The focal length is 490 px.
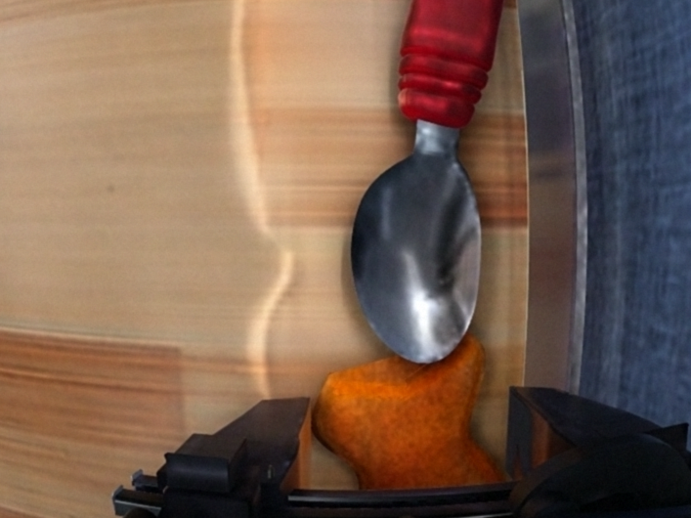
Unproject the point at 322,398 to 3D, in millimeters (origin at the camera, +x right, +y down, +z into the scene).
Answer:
(-6, 34, 118)

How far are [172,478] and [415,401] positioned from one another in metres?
0.065

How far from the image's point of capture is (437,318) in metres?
0.118

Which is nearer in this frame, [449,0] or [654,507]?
[654,507]

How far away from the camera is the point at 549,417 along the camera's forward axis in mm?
85

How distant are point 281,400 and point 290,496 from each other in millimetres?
39

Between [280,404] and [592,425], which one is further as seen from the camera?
[280,404]

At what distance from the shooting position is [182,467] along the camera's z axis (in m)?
0.066

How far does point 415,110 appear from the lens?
4.37 inches

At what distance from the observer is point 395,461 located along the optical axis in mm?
113

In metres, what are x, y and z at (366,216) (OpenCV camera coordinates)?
(0.005, -0.010, 0.115)

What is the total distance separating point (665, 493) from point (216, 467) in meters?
0.067

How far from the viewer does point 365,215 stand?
0.115 meters

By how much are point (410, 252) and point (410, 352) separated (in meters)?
0.024

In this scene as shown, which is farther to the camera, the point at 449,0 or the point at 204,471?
the point at 449,0

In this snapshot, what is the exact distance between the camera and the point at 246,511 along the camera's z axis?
2.51 inches

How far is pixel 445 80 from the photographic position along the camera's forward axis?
0.107 metres
